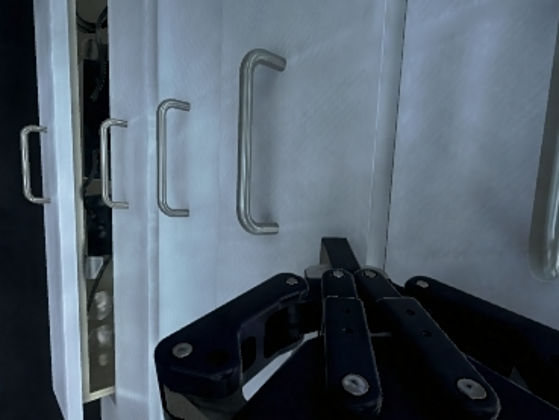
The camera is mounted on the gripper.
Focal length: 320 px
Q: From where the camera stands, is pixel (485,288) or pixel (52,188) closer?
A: pixel (485,288)
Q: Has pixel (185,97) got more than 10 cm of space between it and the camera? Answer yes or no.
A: yes
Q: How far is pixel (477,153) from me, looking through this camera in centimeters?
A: 13.8
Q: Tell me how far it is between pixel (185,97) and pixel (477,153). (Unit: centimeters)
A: 27.0
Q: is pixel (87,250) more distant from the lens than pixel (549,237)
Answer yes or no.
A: yes
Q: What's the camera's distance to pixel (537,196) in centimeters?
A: 9.9
